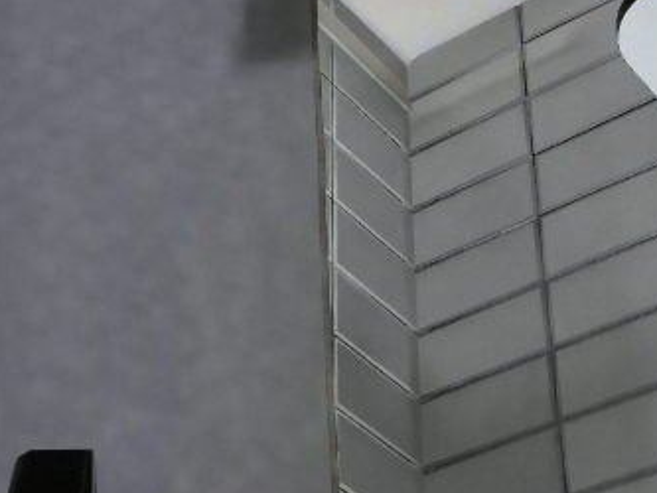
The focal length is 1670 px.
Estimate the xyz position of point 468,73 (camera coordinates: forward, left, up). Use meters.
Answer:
(1.711, -0.142, 0.176)

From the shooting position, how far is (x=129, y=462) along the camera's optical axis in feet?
0.905

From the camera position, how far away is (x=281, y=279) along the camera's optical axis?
0.311 metres

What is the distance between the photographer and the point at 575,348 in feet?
4.708

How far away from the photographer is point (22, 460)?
0.147 meters

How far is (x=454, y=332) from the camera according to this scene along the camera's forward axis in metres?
1.532

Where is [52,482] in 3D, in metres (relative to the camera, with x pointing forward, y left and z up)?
(0.142, 0.024, -0.020)

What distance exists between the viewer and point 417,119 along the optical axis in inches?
67.84

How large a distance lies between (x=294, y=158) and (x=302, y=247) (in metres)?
0.023

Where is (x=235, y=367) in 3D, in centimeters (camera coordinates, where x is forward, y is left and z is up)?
(29.5, 1.6, -2.2)

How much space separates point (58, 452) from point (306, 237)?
0.173m

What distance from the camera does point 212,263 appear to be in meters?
0.308

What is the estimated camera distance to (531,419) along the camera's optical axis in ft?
4.670

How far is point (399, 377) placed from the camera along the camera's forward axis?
1498 mm

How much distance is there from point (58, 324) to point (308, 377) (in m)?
0.046
